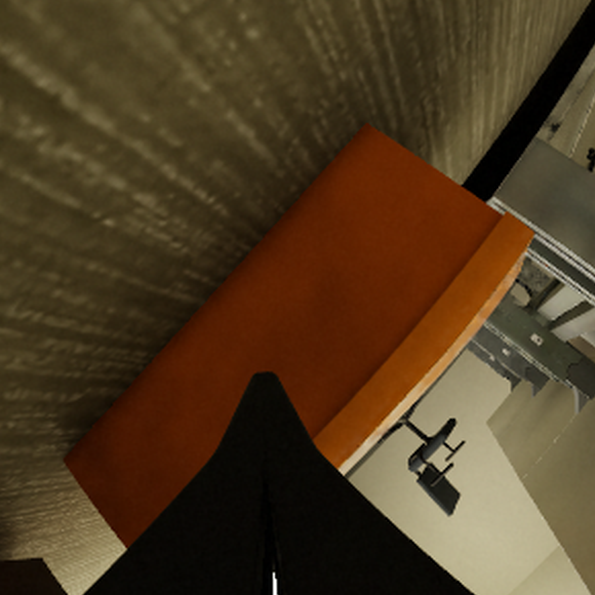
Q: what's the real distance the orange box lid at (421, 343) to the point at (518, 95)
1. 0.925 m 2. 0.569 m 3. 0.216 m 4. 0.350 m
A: 2
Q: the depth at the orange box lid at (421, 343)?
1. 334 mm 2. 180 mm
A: 1
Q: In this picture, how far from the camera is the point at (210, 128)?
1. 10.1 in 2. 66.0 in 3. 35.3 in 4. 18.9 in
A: 1
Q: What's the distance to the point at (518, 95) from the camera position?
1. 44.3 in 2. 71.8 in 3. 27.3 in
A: 3
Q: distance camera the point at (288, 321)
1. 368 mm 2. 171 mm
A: 1
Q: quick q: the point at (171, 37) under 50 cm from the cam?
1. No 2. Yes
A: 2
